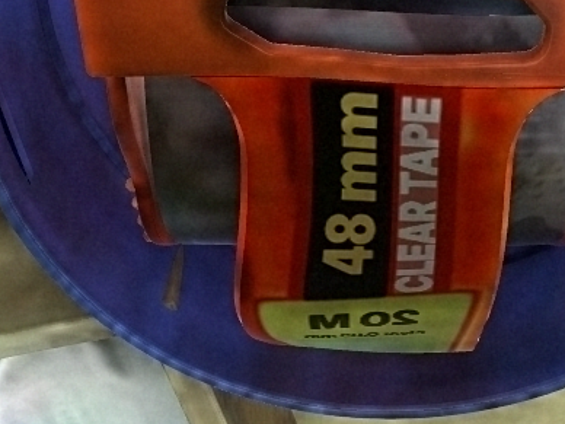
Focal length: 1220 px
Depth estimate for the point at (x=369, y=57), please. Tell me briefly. 118mm.
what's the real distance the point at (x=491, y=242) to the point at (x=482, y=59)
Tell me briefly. Best guess: 26mm.
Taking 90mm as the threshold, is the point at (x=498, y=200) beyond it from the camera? yes
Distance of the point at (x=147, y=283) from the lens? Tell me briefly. 181mm or so.
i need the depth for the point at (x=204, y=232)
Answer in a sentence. The camera is 159mm from the point at (x=204, y=232).
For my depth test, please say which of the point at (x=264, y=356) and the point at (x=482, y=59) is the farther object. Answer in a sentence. I'd go with the point at (x=264, y=356).
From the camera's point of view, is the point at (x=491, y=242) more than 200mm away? no
